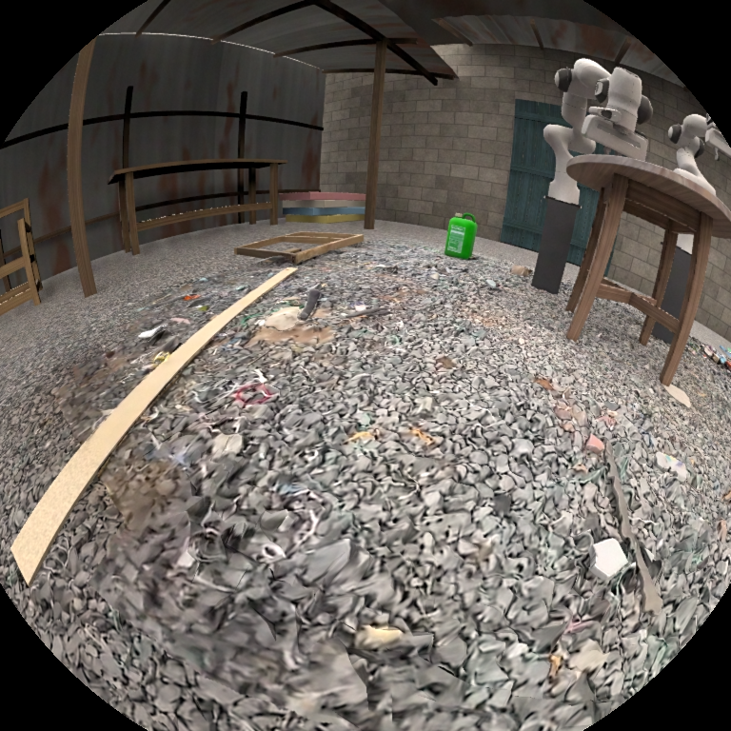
Find the distance between the green plastic jerrycan at pixel (464,232) and the camera. Use a full sentence.
The camera sees the green plastic jerrycan at pixel (464,232) at a depth of 158.9 centimetres.
Looking at this photo, what's the depth of the long thin strip at pixel (624,526)? Use a full sentence.
In this image, the depth of the long thin strip at pixel (624,526) is roughly 22.9 centimetres.
What's farther from the viewpoint: the round brown wooden table at pixel (617,183) or the white block at pixel (602,566)? Use a full sentence.
When the round brown wooden table at pixel (617,183) and the white block at pixel (602,566) are compared by camera distance, the farther is the round brown wooden table.
Which is closer: the pale wooden slat at pixel (69,476), the point at (544,307)? Use a full sentence.
Depth-wise, of the pale wooden slat at pixel (69,476) and the point at (544,307), the nearer is the pale wooden slat at pixel (69,476).
I'd like to know the distance between the white block at pixel (602,566) and the pale wooden slat at pixel (69,476). Use a full sentence.
A string stretched from the white block at pixel (602,566) to the pale wooden slat at pixel (69,476) would measure 66.8 centimetres.
How far does the point at (514,515) lie from the point of view of this shot? Answer in a sentence.
The distance between the camera and the point at (514,515) comes out to 27.9 centimetres.
Which has more distance from the camera: the point at (472,289) or the point at (589,431)? Use a full sentence.
In terms of distance to the camera, between the point at (589,431) and the point at (472,289) the larger belongs to the point at (472,289).
